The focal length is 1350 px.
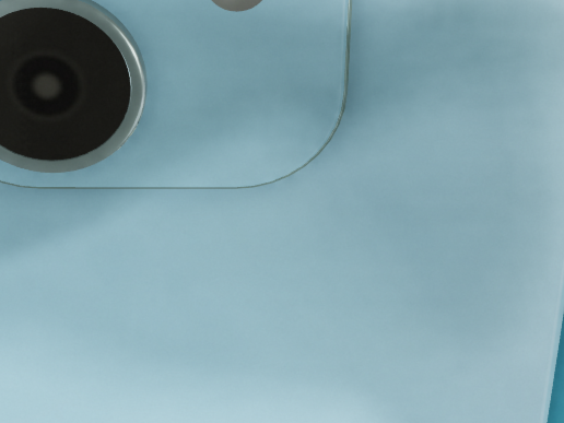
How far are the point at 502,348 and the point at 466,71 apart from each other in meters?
0.036

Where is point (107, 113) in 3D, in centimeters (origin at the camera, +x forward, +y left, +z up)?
(14.1, 1.8, 1.0)

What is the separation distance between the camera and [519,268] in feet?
0.509

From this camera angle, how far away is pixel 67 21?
13.6 centimetres

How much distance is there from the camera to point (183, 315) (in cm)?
15.7

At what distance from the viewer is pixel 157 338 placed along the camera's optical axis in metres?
0.158

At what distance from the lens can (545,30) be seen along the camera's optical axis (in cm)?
14.0

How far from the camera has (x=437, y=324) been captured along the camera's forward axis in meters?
0.159

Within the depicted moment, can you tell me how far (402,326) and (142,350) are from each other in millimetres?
31

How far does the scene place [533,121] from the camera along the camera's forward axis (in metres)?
0.146

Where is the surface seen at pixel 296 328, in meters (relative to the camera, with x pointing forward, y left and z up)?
(0.158, -0.002, -0.014)

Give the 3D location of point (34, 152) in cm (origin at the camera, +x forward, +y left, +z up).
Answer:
(14.3, 2.6, 0.6)

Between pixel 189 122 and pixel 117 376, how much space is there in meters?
0.036

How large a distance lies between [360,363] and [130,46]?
0.049 m

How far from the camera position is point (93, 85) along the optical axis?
0.139m

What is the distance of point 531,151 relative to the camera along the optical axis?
14.8 cm

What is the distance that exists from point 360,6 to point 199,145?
0.023 metres

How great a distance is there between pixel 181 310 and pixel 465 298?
33 millimetres
